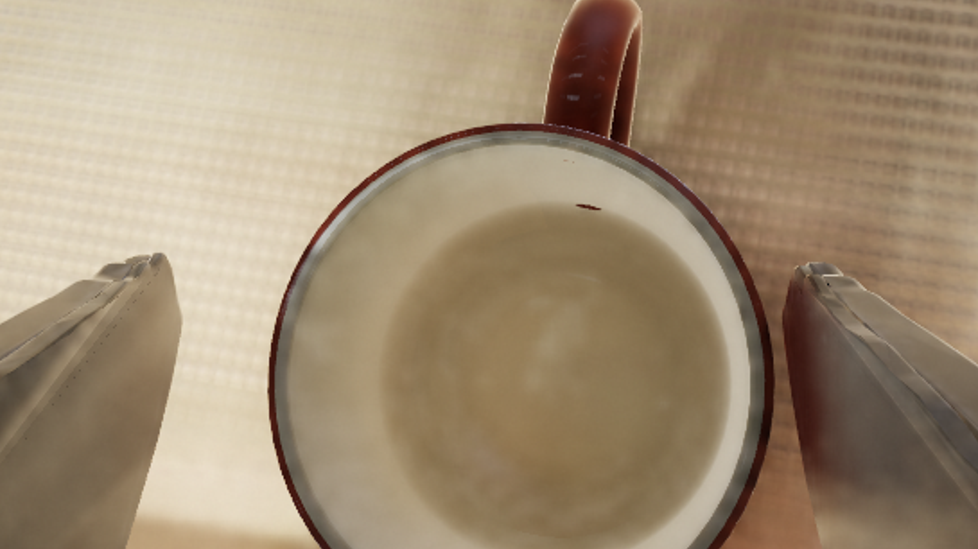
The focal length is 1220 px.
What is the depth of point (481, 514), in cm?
18.2
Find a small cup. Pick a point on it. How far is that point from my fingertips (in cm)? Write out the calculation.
Where the fingertips would meet: pixel (478, 261), depth ≈ 13.7 cm
Small cup: pixel (499, 451), depth ≈ 18.8 cm
Ahead = object depth - fingertip depth = 18.8 - 13.7 = 5.1 cm
Right of the fingertips ≈ 0.2 cm
Down from the fingertips ≈ 3.6 cm
Straight-line distance = √(ahead² + right² + down²) = √(5.1² + 0.2² + 3.6²) = 6.2 cm
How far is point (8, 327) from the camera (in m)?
0.12
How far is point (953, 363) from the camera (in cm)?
10.7
